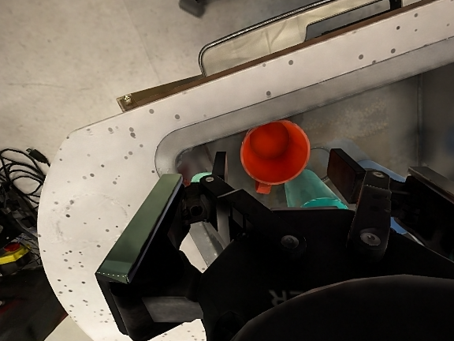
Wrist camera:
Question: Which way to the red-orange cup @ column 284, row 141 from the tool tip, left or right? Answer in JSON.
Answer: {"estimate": "right"}

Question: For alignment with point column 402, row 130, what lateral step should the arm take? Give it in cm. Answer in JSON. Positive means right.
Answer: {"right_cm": 13.4}

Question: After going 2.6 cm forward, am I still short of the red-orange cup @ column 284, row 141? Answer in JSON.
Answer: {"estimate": true}

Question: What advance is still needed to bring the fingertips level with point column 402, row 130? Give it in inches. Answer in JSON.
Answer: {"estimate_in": 2.3}

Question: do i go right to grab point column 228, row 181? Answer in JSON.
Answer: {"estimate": false}

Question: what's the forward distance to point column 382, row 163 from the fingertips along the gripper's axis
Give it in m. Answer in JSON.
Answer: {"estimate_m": 0.057}

